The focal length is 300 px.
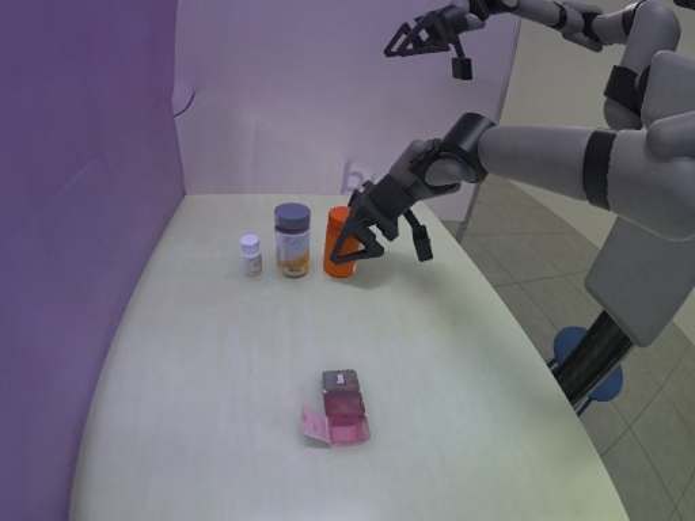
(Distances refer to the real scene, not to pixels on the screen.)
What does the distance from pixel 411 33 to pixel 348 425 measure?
0.530 metres

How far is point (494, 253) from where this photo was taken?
6.914 feet

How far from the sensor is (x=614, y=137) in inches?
5.57

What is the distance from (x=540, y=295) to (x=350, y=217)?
190.0 centimetres

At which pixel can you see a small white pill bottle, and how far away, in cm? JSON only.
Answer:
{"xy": [253, 272], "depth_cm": 44.9}

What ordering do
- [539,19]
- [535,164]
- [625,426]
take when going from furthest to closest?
[625,426] → [539,19] → [535,164]

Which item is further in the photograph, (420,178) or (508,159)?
(420,178)

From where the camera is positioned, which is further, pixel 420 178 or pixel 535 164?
pixel 420 178

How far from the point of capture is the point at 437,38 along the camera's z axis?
366 mm

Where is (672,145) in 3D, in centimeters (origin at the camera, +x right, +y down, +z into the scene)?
(19.2, -6.8, 9.5)

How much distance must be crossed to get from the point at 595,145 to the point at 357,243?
34.4cm

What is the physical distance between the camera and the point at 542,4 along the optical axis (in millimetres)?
352

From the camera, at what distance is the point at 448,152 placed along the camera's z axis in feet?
0.952

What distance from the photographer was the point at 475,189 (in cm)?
81.2

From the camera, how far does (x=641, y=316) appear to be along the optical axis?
11.43 inches

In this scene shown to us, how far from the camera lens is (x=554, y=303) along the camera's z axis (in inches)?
66.66

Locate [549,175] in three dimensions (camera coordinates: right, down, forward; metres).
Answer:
(0.161, -0.068, 0.199)

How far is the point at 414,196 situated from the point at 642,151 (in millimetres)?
291
